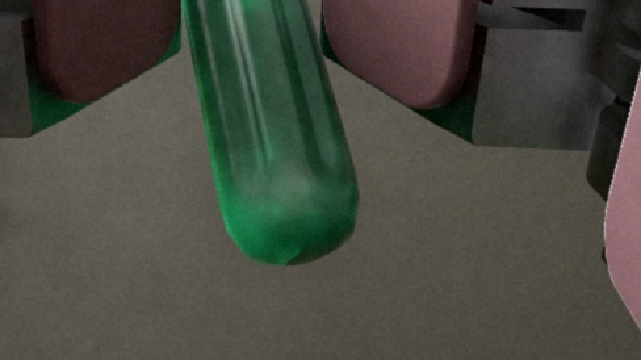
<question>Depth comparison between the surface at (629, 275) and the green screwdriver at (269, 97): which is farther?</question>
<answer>the green screwdriver at (269, 97)</answer>
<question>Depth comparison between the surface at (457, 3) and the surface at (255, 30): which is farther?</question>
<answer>the surface at (255, 30)</answer>
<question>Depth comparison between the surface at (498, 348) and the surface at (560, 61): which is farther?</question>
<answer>the surface at (498, 348)</answer>
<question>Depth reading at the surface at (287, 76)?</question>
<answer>4.8 inches</answer>
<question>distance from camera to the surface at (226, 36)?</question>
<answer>5.1 inches</answer>
